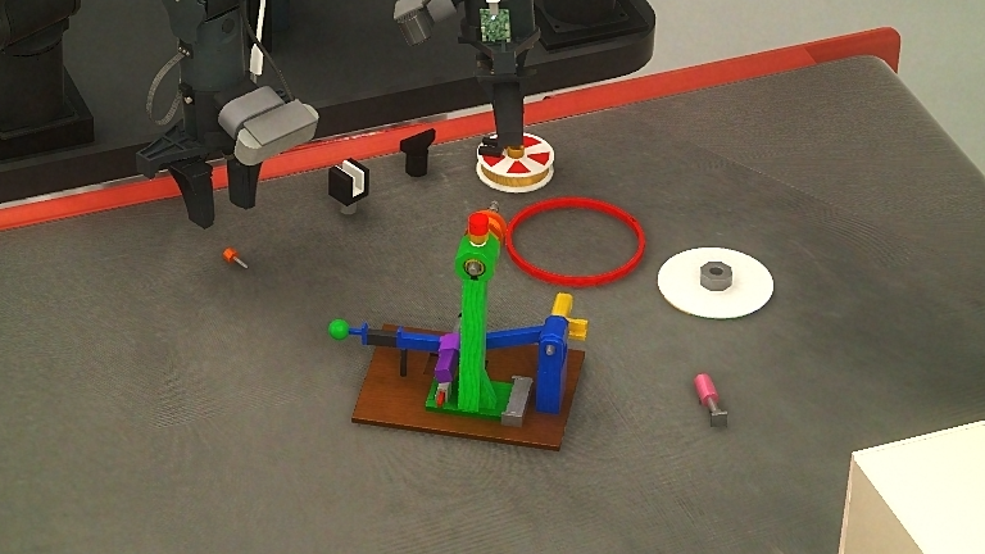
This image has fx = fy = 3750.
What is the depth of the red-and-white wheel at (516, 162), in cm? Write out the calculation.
Actual span ≈ 6.9 cm
Edge pixels: (478, 162), (552, 162)
Span in the image = 552 − 478 = 74 px
Distance = focal length × actual span ÷ span in the image = 3750 × 6.9 ÷ 74 = 349.7 cm
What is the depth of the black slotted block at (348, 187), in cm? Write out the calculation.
Actual span ≈ 5.2 cm
Edge pixels: (348, 158), (348, 214)
Span in the image = 214 − 158 = 56 px
Distance = focal length × actual span ÷ span in the image = 3750 × 5.2 ÷ 56 = 348.2 cm
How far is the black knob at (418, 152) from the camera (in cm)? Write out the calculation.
Actual span ≈ 4.2 cm
Edge pixels: (418, 133), (418, 176)
Span in the image = 176 − 133 = 43 px
Distance = focal length × actual span ÷ span in the image = 3750 × 4.2 ÷ 43 = 366.3 cm
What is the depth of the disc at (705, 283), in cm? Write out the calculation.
Actual span ≈ 10.4 cm
Edge pixels: (658, 283), (773, 283)
Span in the image = 773 − 658 = 115 px
Distance = focal length × actual span ÷ span in the image = 3750 × 10.4 ÷ 115 = 339.1 cm
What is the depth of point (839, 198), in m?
3.493
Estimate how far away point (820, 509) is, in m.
3.133
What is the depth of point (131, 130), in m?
3.590
